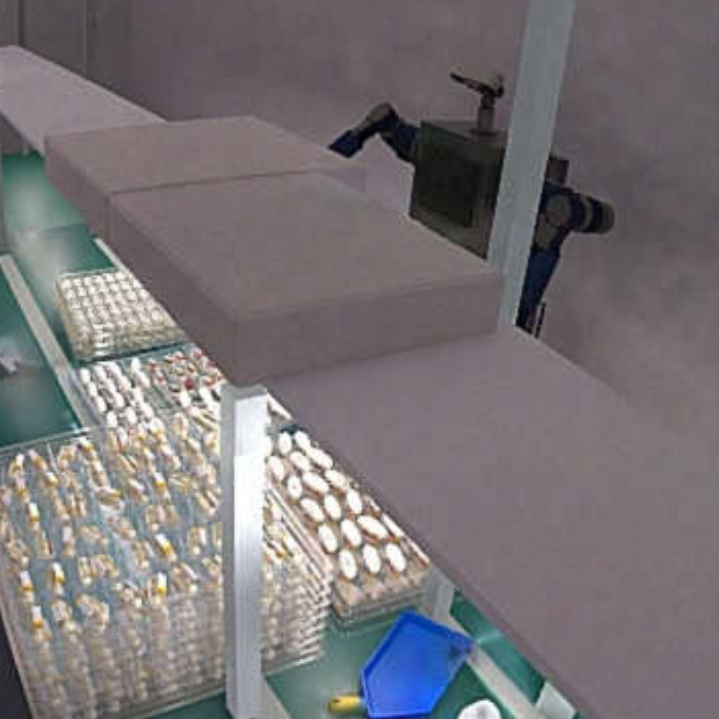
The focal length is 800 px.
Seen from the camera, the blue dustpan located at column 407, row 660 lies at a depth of 118.8 cm.
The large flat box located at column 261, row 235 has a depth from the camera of 94.8 cm.
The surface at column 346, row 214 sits 104.6 cm from the camera.
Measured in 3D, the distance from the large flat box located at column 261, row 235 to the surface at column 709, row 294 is 136.9 cm.
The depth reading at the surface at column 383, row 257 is 91.5 cm.
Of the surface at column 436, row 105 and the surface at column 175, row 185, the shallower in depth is the surface at column 175, row 185.
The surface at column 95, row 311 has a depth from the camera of 199.8 cm.
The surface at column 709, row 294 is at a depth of 188.7 cm.
